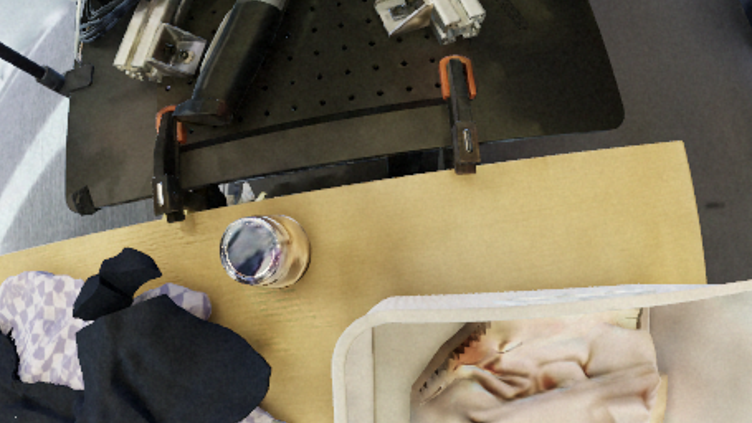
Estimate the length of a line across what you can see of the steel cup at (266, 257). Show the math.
Real size ≈ 5.3 cm
Edge pixels: (266, 215), (266, 287)
Apparent size = 287 - 215 = 72 px
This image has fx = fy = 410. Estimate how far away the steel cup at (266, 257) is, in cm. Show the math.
Distance = focal length · real size / apparent size = 410 · 5.3 / 72 = 30.2 cm
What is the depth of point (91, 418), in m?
0.228
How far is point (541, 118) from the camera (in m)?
0.364
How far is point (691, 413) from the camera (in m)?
0.265
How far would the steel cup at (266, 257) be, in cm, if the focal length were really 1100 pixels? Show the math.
Distance = focal length · real size / apparent size = 1100 · 5.3 / 72 = 81.0 cm
